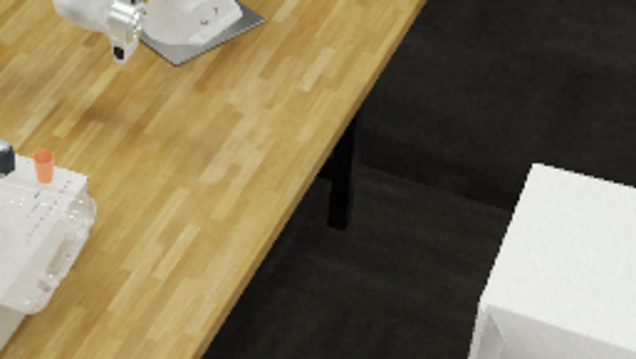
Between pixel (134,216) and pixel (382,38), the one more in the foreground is pixel (134,216).
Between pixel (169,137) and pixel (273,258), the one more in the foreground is pixel (169,137).
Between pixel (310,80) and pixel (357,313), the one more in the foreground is pixel (310,80).
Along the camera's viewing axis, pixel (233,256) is 9.1 feet out.
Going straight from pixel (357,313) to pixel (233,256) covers 3.2 feet.
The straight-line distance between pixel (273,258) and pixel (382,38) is 2.5 feet.
